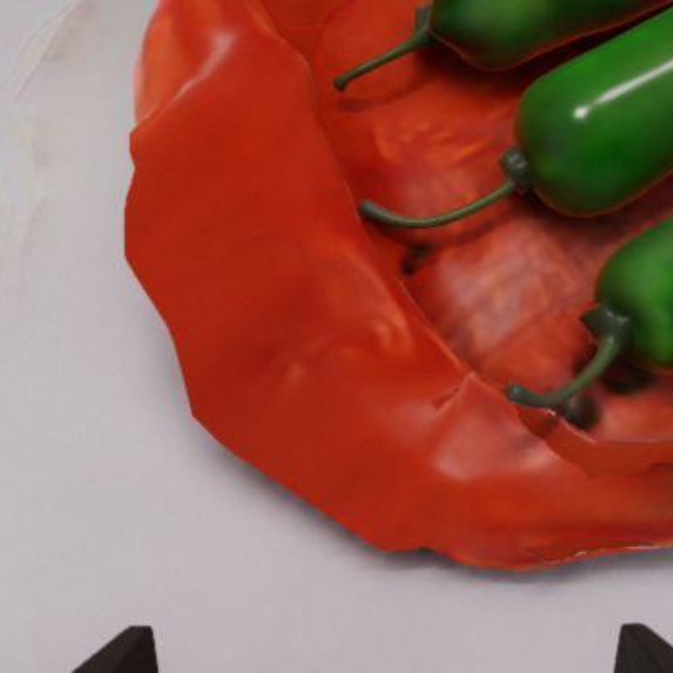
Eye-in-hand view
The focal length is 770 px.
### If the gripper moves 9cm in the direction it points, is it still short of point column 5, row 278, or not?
Yes.

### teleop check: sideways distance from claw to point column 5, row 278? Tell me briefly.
Best guess: 11.5cm to the left.

